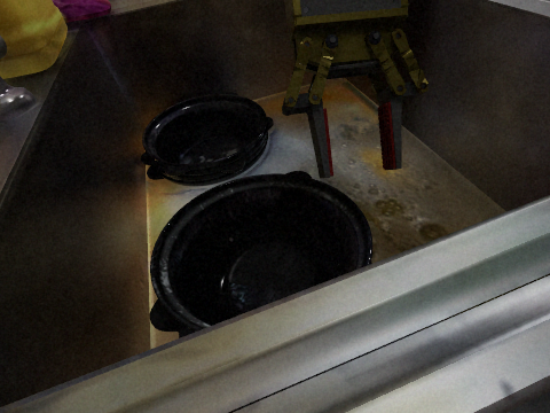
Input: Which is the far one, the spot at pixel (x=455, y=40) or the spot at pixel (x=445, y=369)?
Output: Looks like the spot at pixel (x=455, y=40).
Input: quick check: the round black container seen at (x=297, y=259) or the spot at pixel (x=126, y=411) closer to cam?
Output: Pretty sure it's the spot at pixel (x=126, y=411).
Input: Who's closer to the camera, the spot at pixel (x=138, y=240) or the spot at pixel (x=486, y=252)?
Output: Looks like the spot at pixel (x=486, y=252).
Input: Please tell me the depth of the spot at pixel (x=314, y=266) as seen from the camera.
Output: Close to 320mm.
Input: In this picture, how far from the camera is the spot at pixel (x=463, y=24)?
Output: Depth: 306mm.
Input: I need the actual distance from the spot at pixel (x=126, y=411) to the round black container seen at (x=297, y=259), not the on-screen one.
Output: About 250mm.
